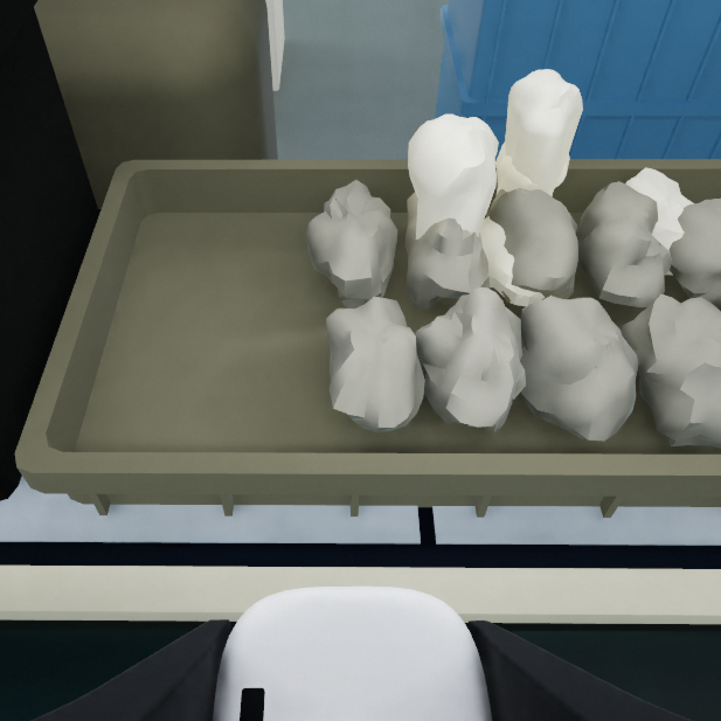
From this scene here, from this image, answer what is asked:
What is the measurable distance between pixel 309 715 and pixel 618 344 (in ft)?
1.414

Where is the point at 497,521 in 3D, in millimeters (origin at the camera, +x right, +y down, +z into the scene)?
(90, 106, 453)

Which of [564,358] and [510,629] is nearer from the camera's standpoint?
[510,629]

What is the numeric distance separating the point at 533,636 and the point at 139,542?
25.3 centimetres

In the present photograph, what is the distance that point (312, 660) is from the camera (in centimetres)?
7.4

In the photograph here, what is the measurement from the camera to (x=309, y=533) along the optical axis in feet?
1.450

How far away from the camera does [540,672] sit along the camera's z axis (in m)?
0.062

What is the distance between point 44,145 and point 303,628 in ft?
1.728

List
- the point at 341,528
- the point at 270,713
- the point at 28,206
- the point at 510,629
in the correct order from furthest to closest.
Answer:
1. the point at 28,206
2. the point at 341,528
3. the point at 510,629
4. the point at 270,713

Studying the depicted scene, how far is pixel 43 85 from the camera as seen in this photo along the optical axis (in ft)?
1.675

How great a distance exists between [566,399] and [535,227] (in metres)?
0.149

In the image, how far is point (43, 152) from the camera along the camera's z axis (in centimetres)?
50.9

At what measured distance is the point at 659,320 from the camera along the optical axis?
0.491 meters

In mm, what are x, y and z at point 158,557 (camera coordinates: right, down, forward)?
(-129, 126, 429)

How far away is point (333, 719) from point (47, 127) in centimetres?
54.6

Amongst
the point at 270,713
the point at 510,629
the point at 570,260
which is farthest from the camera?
the point at 570,260

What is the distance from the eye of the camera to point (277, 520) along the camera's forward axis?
447 mm

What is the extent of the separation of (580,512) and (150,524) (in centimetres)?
28.4

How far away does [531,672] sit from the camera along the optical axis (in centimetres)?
6.2

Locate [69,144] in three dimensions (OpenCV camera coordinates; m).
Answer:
(-0.237, -0.175, 0.559)

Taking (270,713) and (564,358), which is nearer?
(270,713)

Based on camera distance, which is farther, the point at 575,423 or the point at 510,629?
the point at 575,423

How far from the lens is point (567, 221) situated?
1.756 ft
